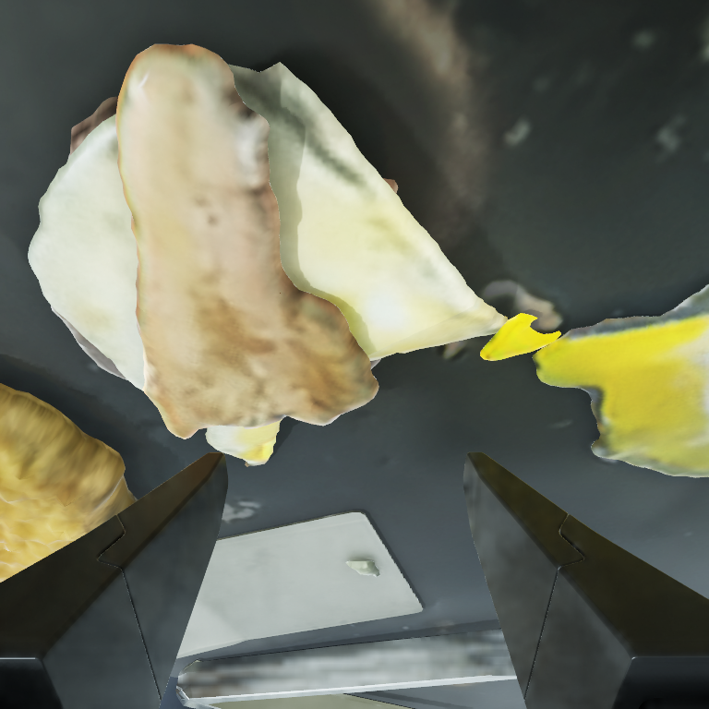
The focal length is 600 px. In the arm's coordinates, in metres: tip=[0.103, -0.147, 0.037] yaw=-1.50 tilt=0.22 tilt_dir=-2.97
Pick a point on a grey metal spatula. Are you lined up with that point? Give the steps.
Grey metal spatula: pixel (288, 570)
Where the gripper would land: (344, 390)
Error right in the picture ≈ -0.028 m
Error up in the picture ≈ -0.149 m
Picture right, in the arm's axes = (cos(yaw), sin(yaw)) = (cos(-1.50), sin(-1.50)) = (0.071, -0.997)
Picture up, in the arm's axes = (-sin(yaw), cos(yaw)) = (0.997, 0.071)
Move = error right · picture right + error up · picture up = -0.028 · (0.071, -0.997) + (-0.149) · (0.997, 0.071) = (-0.151, 0.017) m
Target = tip + move = (0.103, -0.147) + (-0.151, 0.017) = (-0.048, -0.130) m
Length of the move = √((-0.151)² + 0.017²) = 0.152 m
Lined up (within 0.02 m)? 0.152 ≥ 0.02, so no
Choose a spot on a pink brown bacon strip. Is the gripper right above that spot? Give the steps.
Pink brown bacon strip: pixel (185, 167)
Where the gripper would land: (344, 390)
Error right in the picture ≈ -0.030 m
Error up in the picture ≈ 0.067 m
Picture right, in the arm's axes = (cos(yaw), sin(yaw)) = (cos(-1.50), sin(-1.50)) = (0.071, -0.997)
Picture up, in the arm's axes = (-sin(yaw), cos(yaw)) = (0.997, 0.071)
Move = error right · picture right + error up · picture up = -0.030 · (0.071, -0.997) + 0.067 · (0.997, 0.071) = (0.065, 0.035) m
Target = tip + move = (0.103, -0.147) + (0.065, 0.035) = (0.168, -0.112) m
Length of the move = √(0.065² + 0.035²) = 0.074 m
Lined up (within 0.02 m)? 0.074 ≥ 0.02, so no
